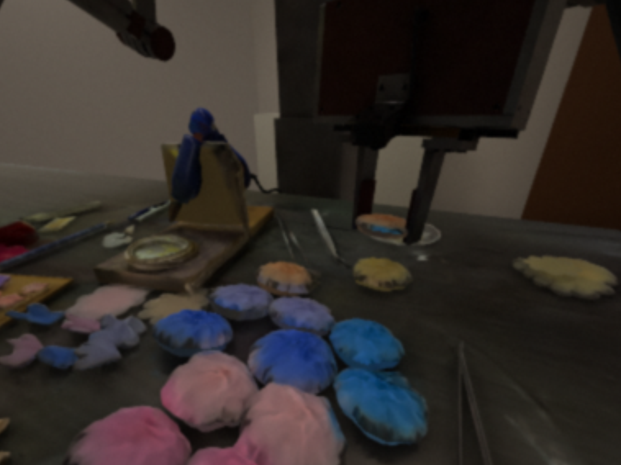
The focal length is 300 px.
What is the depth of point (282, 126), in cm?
57.5
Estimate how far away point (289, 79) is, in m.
0.54
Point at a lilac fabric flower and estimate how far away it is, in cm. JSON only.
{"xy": [251, 302], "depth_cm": 22.1}
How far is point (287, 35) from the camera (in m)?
0.51
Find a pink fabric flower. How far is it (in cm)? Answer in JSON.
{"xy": [199, 393], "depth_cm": 14.7}
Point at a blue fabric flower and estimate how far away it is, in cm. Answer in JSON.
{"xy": [372, 338], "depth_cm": 18.6}
